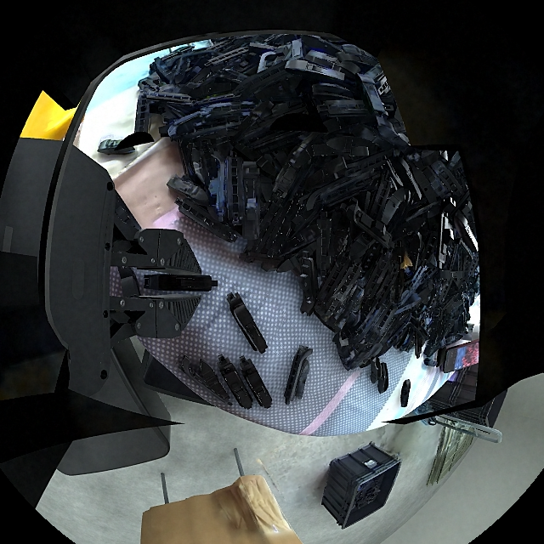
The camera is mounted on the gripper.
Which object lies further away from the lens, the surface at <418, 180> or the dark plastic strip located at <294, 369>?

the dark plastic strip located at <294, 369>

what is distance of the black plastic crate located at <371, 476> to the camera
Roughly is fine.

93 centimetres

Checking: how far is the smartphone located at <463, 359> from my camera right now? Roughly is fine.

37 centimetres

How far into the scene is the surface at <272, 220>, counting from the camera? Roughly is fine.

24 centimetres

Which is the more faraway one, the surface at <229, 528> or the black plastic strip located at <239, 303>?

the surface at <229, 528>

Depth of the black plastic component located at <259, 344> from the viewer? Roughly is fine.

24 centimetres

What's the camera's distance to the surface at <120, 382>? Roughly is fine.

56 centimetres

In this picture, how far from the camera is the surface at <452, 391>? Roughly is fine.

115 centimetres

